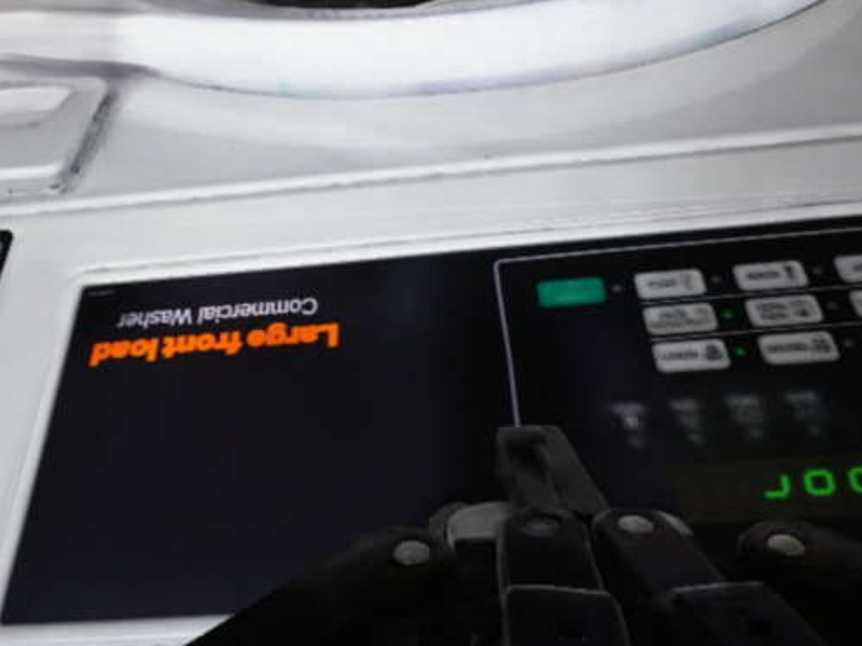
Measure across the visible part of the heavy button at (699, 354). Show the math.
True span ≈ 2.3 cm
Edge pixels: (655, 358), (726, 353)
Apparent span = sqrt((726 - 655)^2 + (358 - 353)^2) = 71 px
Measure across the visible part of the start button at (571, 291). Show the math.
True span ≈ 2.3 cm
Edge pixels: (539, 294), (604, 289)
Apparent span = sqrt((604 - 539)^2 + (294 - 289)^2) = 65 px
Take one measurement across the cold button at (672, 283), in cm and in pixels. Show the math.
True span ≈ 2.3 cm
Edge pixels: (636, 286), (703, 281)
Apparent span = sqrt((703 - 636)^2 + (286 - 281)^2) = 67 px
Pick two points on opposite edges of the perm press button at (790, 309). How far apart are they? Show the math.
True span ≈ 2.4 cm
Edge pixels: (747, 313), (820, 307)
Apparent span = sqrt((820 - 747)^2 + (313 - 307)^2) = 73 px
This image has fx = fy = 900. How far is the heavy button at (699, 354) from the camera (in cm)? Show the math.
Distance = focal length * true span / apparent span = 900 * 2.3 / 71 = 29.2 cm
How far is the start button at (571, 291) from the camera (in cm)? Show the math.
Distance = focal length * true span / apparent span = 900 * 2.3 / 65 = 31.8 cm
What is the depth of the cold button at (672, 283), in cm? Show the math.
Distance = focal length * true span / apparent span = 900 * 2.3 / 67 = 30.9 cm
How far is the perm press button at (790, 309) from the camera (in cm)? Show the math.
Distance = focal length * true span / apparent span = 900 * 2.4 / 73 = 29.6 cm
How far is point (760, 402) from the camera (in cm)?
28.4
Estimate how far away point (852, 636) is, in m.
0.115
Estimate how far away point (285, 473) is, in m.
0.291
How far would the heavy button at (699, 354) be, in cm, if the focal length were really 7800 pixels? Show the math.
Distance = focal length * true span / apparent span = 7800 * 2.3 / 71 = 252.7 cm
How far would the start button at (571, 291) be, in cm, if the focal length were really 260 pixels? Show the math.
Distance = focal length * true span / apparent span = 260 * 2.3 / 65 = 9.2 cm
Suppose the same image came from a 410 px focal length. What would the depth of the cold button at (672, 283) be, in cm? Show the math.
Distance = focal length * true span / apparent span = 410 * 2.3 / 67 = 14.1 cm
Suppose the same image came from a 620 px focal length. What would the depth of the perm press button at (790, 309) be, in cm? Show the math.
Distance = focal length * true span / apparent span = 620 * 2.4 / 73 = 20.4 cm
